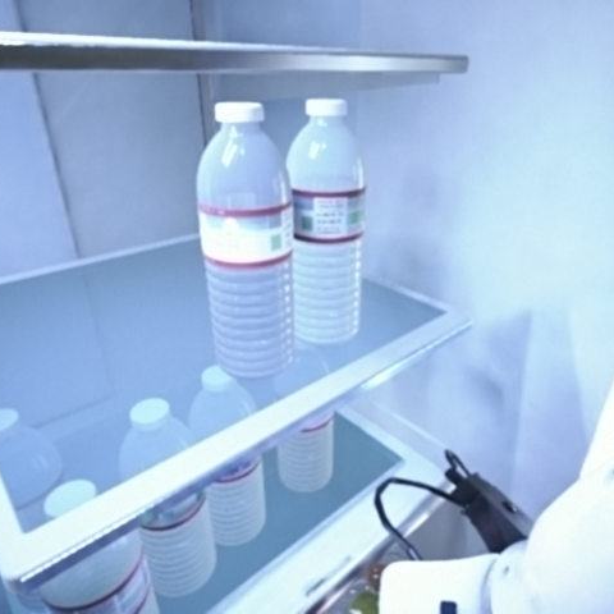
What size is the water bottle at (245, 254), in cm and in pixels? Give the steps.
True span ≈ 19.2 cm
Endpoints: (243, 103), (248, 381)
Apparent span = sqrt((248 - 243)^2 + (381 - 103)^2) = 278 px
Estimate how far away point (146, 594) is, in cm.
33.5
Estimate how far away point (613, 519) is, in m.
0.183
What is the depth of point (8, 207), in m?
0.522
